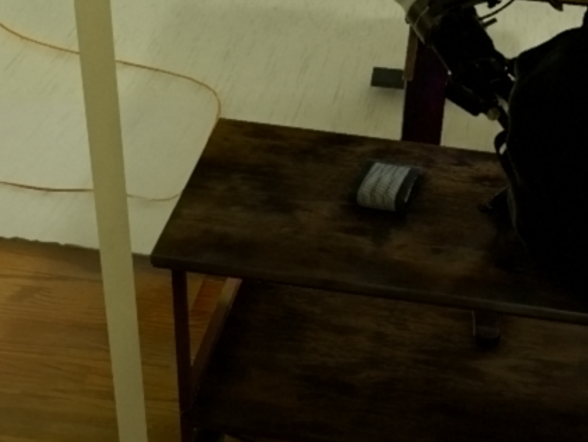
1. What's the distance from my viewpoint to the point at (x=46, y=294)?
A) 2.61 m
B) 1.28 m
A) 2.61 m
2. I need to know if the point at (x=324, y=274) is closer than 3 m to the camera.
A) Yes
B) No
A) Yes
3. distance camera the point at (x=451, y=38)
A) 0.73 m
B) 3.01 m
C) 1.48 m
D) 0.36 m
C) 1.48 m
4. For this photo, is the point at (x=475, y=79) or the point at (x=31, y=316) closer to the camera?
A) the point at (x=475, y=79)
B) the point at (x=31, y=316)
A) the point at (x=475, y=79)
5. Guess how far the point at (x=469, y=211) is from the lens.
A) 3.09 m
B) 1.61 m
B) 1.61 m
6. What depth would a depth sensor at the camera report for the point at (x=147, y=273)?
A) 1.74 m
B) 4.08 m
C) 1.14 m
D) 2.66 m
D) 2.66 m
